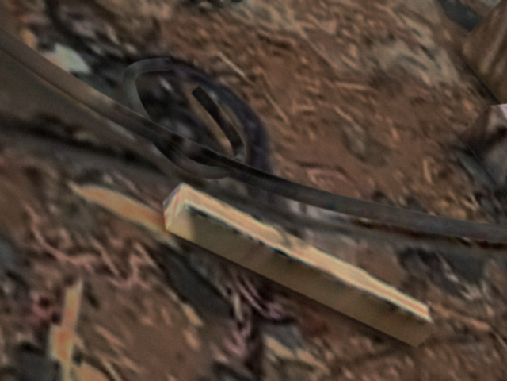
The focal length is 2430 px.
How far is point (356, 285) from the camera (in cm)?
96.6
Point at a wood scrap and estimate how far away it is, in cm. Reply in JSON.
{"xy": [389, 307], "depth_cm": 97.3}
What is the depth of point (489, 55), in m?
1.185
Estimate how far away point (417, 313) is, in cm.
98.2
